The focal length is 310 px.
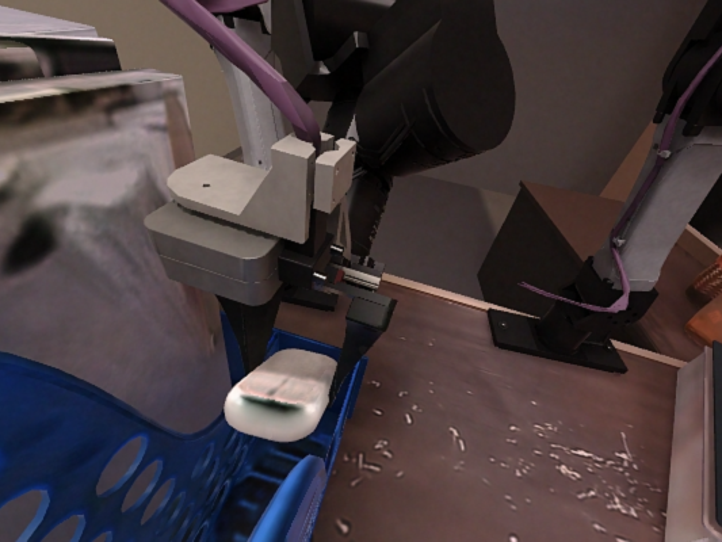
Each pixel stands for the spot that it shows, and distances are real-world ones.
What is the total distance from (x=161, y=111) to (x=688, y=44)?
17.57 inches

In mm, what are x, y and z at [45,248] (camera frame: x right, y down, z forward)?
(-116, -8, 120)

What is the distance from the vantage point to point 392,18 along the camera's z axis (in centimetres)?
14.0

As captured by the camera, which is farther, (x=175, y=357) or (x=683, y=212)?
(x=683, y=212)

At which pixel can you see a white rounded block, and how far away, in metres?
(285, 404), 0.186 metres

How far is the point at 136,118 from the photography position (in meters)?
0.142

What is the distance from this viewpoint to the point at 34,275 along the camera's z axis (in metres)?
0.119

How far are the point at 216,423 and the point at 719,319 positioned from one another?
3.480 feet

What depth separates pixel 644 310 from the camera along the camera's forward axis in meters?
0.380

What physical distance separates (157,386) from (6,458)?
136 millimetres

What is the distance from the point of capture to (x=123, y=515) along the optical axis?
143mm

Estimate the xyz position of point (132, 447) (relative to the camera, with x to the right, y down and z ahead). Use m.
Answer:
(-0.144, 0.112, 0.204)

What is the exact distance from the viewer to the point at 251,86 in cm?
35.2

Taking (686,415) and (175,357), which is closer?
(175,357)

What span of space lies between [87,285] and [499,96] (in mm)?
203

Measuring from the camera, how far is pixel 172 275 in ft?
0.364

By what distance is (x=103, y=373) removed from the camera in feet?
0.539
